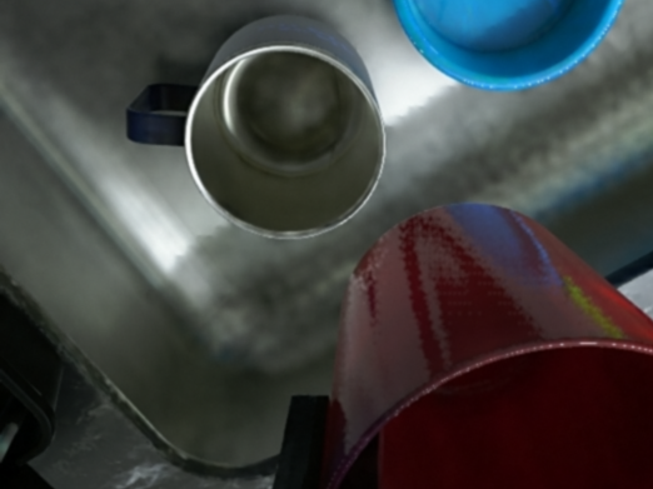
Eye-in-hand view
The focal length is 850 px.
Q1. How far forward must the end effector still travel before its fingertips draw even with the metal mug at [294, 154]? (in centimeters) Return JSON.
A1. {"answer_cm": 31.7}

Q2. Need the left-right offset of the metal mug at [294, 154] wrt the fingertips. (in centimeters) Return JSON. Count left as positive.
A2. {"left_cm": 4.6}

